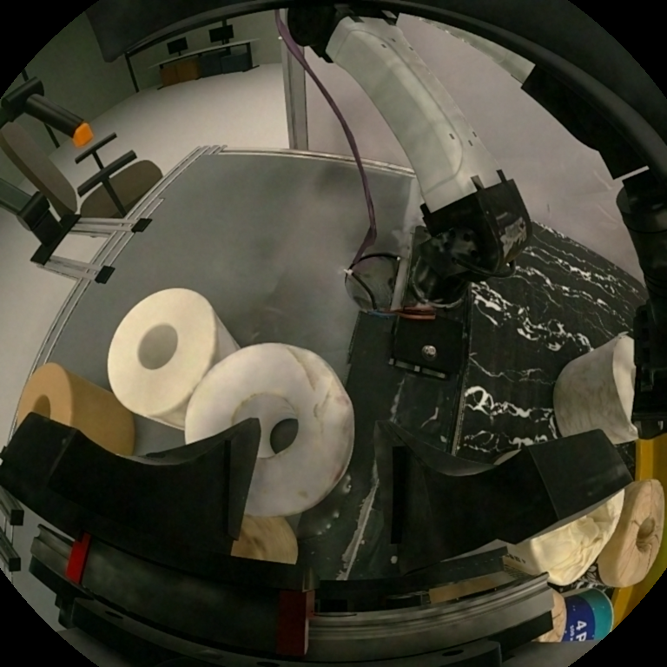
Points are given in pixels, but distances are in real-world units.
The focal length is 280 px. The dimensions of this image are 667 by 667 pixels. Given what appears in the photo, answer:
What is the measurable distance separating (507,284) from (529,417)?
18.5 cm

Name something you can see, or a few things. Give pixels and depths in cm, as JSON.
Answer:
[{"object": "white roll", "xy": [187, 336], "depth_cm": 18.4}]

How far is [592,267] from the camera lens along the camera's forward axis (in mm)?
371

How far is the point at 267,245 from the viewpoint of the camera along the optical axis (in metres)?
0.358

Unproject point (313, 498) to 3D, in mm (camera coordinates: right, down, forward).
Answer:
(-11, 93, 140)

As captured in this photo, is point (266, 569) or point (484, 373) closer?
point (266, 569)

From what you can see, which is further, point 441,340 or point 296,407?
point 441,340

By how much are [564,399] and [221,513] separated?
346 millimetres

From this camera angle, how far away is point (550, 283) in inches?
13.54

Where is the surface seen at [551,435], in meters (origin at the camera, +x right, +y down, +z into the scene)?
(0.255, 0.119, 0.244)

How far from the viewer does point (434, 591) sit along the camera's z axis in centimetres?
15.1

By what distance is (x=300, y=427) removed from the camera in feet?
0.520

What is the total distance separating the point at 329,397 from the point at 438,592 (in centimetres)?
19.1

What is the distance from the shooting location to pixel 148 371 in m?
0.171

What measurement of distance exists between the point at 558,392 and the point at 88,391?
50.2cm

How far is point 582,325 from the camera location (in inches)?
12.28

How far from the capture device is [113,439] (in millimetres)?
202
